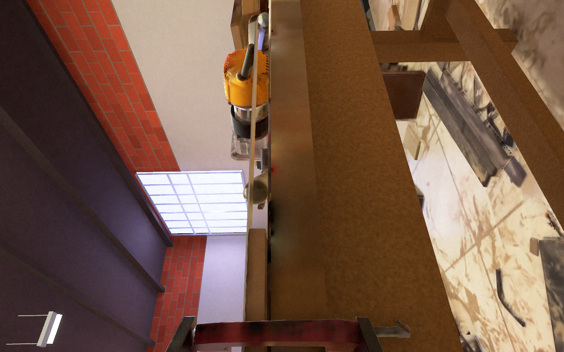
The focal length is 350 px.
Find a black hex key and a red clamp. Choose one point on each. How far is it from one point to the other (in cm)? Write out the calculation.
Black hex key: pixel (500, 298), depth ≈ 91.6 cm
Red clamp: pixel (229, 333), depth ≈ 15.3 cm
Gap across the image ≈ 65.2 cm
Depth gap = 91.6 - 15.3 = 76.3 cm
Straight-line distance = √(gap across the image² + depth gap²) = √(65.2² + 76.3²) = 100.4 cm
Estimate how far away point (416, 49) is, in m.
0.837
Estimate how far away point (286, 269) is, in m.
0.221
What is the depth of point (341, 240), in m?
0.268
